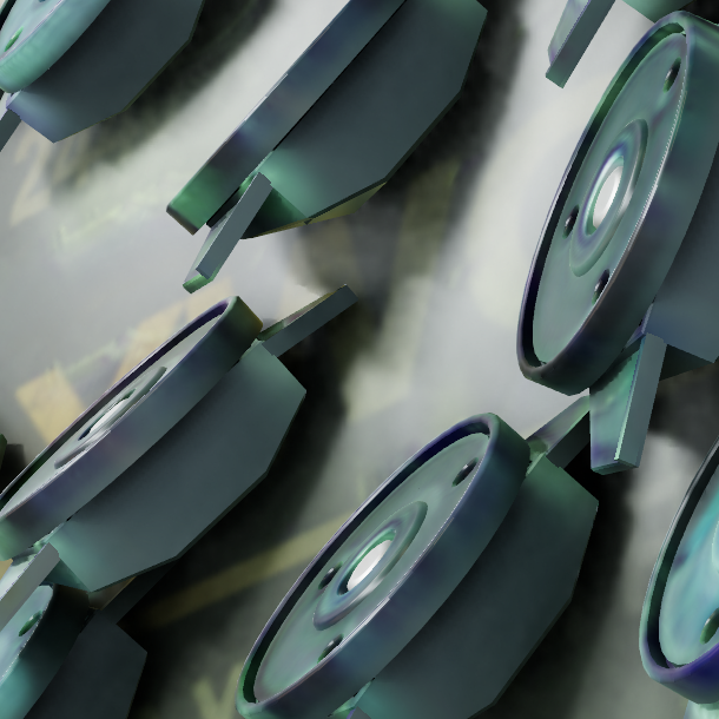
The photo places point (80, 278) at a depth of fifty centimetres.
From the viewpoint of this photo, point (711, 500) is thirty-nine centimetres away.
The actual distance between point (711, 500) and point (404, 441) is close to six centimetres.
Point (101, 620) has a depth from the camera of forty-five centimetres.
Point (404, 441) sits forty-four centimetres from the camera.
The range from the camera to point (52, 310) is fifty-one centimetres.
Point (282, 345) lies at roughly forty-five centimetres from the camera.
